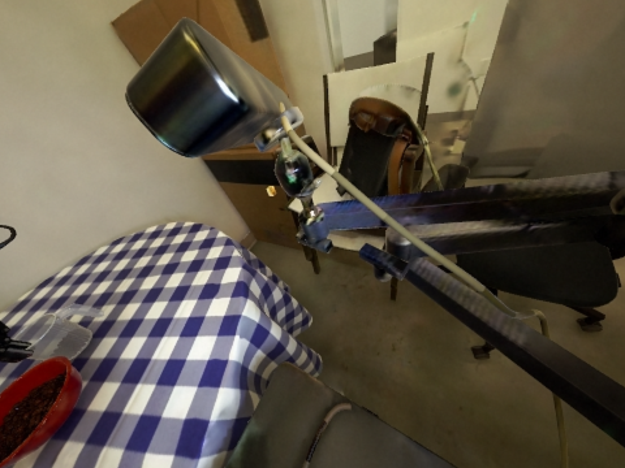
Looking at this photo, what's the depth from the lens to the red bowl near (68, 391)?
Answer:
358 mm
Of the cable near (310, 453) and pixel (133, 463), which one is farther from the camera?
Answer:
Pixel (133, 463)
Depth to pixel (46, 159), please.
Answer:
759 mm
